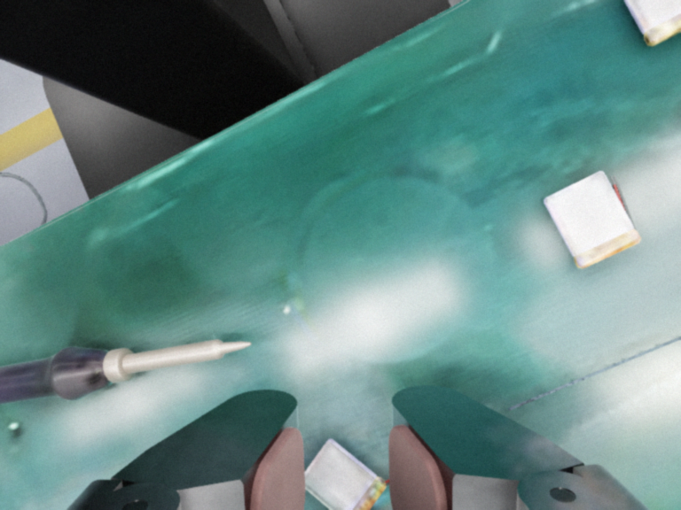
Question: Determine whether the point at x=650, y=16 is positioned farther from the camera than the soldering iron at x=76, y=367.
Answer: No

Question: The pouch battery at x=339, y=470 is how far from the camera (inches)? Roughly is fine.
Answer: 8 inches

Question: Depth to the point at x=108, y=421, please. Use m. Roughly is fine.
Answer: 0.23 meters

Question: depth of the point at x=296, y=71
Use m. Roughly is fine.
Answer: 0.71 meters

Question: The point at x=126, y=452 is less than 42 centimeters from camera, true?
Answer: Yes

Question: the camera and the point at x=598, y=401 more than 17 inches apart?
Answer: No

